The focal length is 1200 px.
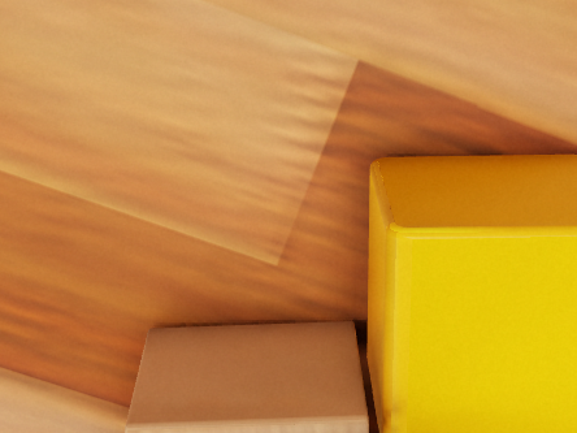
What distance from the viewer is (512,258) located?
0.134m

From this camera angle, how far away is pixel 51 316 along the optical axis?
0.551 feet

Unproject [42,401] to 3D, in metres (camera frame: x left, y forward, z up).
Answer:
(0.036, 0.172, -0.027)

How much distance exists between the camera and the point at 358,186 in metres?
0.162

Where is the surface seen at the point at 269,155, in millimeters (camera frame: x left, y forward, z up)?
(2, 161, 8)

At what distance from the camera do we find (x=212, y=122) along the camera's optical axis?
0.522 feet

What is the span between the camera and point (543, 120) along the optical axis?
0.159 meters

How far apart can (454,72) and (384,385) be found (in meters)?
0.043

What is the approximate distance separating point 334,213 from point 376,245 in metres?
0.016

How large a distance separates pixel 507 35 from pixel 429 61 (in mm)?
10

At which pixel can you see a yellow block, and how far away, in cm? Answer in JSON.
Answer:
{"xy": [504, 260], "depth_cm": 13.4}

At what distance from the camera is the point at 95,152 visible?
0.526 feet

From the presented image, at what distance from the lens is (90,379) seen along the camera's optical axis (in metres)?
0.171

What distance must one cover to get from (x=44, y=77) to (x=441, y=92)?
5.1cm

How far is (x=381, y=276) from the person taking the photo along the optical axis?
0.465 feet
